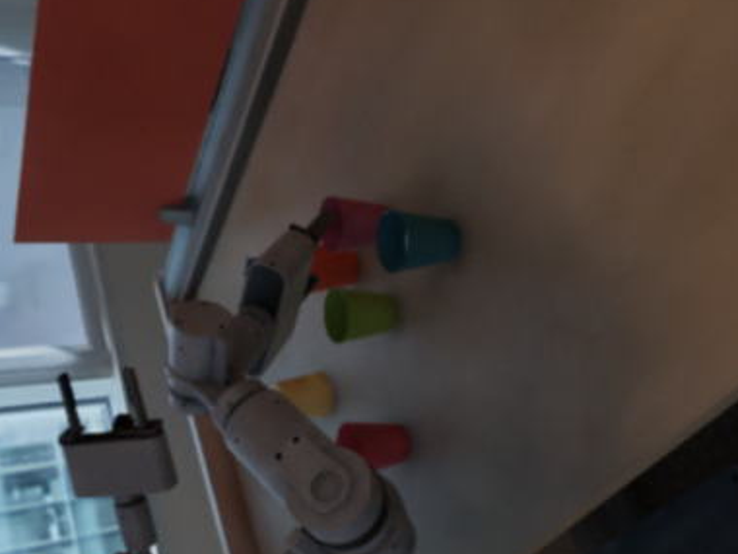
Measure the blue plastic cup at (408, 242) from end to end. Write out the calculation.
Physical span ≈ 10.3 cm
Edges: (376, 242), (460, 242)
Apparent span = 460 - 376 = 84 px
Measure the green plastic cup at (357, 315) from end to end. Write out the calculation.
Physical span ≈ 10.4 cm
Edges: (324, 315), (398, 315)
Apparent span = 398 - 324 = 74 px
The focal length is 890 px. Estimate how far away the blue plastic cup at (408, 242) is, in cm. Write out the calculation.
Depth = focal length · physical span / apparent span = 890 · 10.3 / 84 = 109.1 cm
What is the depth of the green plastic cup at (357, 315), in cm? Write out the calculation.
Depth = focal length · physical span / apparent span = 890 · 10.4 / 74 = 125.1 cm
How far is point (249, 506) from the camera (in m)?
1.806
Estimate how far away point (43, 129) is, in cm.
150.3
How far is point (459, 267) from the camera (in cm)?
108.8
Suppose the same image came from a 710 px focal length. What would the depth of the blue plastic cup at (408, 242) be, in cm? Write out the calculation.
Depth = focal length · physical span / apparent span = 710 · 10.3 / 84 = 87.1 cm
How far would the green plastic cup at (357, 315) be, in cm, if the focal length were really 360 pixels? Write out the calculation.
Depth = focal length · physical span / apparent span = 360 · 10.4 / 74 = 50.6 cm
